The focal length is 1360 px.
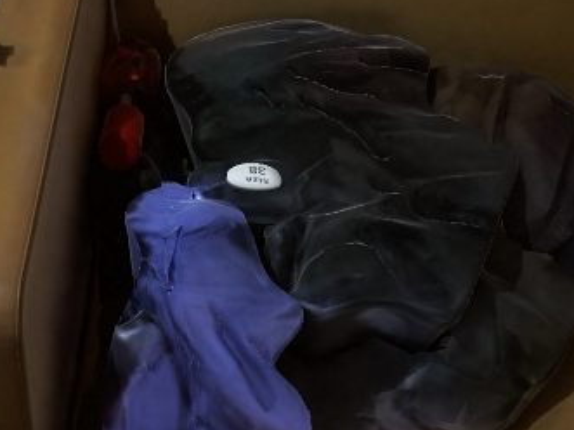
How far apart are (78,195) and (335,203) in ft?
0.71

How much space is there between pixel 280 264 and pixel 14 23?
0.937 ft

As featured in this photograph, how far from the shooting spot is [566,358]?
3.904 ft

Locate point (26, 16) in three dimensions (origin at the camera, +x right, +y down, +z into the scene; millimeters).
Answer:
(-205, -157, 1069)

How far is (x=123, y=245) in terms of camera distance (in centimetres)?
114.6

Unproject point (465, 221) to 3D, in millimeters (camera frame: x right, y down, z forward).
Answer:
(146, 5, 1121)

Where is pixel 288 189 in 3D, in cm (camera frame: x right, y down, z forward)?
(0.1, -2.0, 107.8)

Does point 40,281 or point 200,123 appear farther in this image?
point 200,123

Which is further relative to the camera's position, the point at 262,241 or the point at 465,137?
the point at 465,137

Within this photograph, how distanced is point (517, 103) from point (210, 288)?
415 millimetres

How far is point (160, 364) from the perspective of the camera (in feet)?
3.11

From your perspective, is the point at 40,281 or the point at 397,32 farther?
the point at 397,32

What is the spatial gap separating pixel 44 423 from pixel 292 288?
0.20 m

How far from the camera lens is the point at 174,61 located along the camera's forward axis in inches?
49.25

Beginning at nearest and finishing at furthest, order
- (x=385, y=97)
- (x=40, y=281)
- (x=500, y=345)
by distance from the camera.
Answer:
1. (x=40, y=281)
2. (x=500, y=345)
3. (x=385, y=97)

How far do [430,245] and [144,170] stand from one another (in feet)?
0.79

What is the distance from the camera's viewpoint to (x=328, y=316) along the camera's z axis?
3.214ft

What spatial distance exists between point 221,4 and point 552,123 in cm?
33.3

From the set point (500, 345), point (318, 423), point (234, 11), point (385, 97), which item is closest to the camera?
point (318, 423)

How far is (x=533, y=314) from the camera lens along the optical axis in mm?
1120

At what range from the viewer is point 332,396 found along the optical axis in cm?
105.0

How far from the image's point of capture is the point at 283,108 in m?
1.14

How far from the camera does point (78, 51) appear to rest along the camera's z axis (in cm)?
109.4
